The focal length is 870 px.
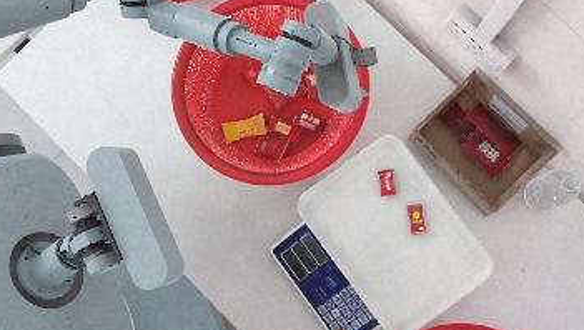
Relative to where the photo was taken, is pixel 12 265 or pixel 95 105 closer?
pixel 12 265

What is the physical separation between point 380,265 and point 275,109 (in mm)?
360

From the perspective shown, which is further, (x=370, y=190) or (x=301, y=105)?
(x=301, y=105)

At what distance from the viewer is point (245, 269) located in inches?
63.18

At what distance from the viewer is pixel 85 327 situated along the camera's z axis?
0.980 metres

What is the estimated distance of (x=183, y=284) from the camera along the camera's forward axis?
1982 mm

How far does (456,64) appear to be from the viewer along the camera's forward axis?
5.284 ft

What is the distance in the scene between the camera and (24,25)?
4.023 ft

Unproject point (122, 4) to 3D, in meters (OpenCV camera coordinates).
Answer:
(-0.269, -0.255, 1.370)

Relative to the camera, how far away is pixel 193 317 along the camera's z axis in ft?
6.468

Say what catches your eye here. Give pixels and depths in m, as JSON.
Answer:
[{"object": "white wall socket", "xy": [473, 40], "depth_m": 1.402}, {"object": "red packet", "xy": [485, 154], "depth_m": 1.600}, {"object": "clear plastic container", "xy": [566, 190], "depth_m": 1.430}, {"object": "brown box", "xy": [501, 189], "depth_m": 1.609}, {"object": "red basket", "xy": [192, 119], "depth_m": 1.543}, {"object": "white tray", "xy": [416, 284], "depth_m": 1.492}]

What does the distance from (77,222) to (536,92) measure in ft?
2.761

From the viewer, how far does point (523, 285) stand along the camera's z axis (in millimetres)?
1592

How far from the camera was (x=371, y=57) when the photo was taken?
134.8 centimetres

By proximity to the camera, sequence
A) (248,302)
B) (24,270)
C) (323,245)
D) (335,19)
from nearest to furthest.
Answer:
(24,270), (335,19), (323,245), (248,302)

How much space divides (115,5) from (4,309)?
34.87 inches

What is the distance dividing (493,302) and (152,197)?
2.900 feet

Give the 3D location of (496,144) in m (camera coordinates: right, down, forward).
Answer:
(0.372, -0.038, 1.604)
